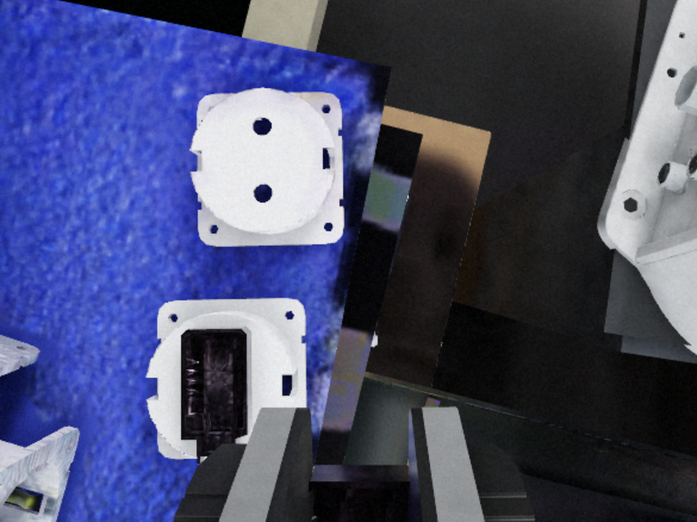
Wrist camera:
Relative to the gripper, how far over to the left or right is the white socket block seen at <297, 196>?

21 mm to the left, roughly.

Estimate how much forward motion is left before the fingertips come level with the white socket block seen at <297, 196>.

102 mm from the fingertips.

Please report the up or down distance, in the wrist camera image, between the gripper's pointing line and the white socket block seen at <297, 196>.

The white socket block seen at <297, 196> is 19 mm up.

